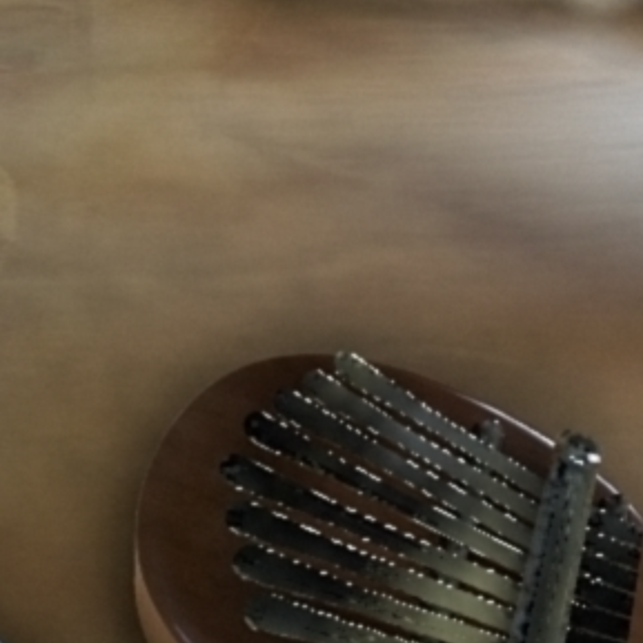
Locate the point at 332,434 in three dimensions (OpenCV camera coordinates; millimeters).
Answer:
(1, 14, 111)

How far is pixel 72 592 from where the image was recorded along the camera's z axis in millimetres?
118

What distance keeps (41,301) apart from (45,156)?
0.035 meters

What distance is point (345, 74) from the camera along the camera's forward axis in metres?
0.198

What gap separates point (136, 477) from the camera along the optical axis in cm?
13.1

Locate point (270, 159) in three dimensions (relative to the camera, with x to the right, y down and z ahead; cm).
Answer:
(-1.0, -3.1, 17.8)

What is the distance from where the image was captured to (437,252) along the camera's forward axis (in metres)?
0.169

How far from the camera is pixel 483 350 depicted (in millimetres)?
157

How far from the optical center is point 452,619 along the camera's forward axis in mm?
103

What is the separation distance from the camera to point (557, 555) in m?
0.108

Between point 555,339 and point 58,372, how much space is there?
0.272ft

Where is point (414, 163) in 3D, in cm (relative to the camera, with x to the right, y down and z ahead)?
(1.8, -3.1, 18.4)

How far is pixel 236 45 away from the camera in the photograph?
19.8cm

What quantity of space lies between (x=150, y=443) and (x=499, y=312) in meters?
0.066

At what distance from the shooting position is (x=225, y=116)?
18.3cm
